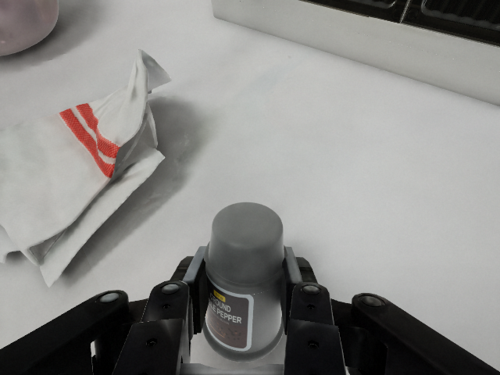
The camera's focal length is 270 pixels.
Operator: Calculate the end-effector-frame translation, excluding approach, that aligns the gripper with the red striped towel at (75,184). Report lengths in meters.
Robot: Move 0.125 m to the left and 0.031 m up to align with the red striped towel at (75,184).
Operator: Is the gripper going to be short of the red striped towel at (75,184) even after moving 0.1 m in the direction it points? Write 1 for yes and 0 for no.
Robot: 0
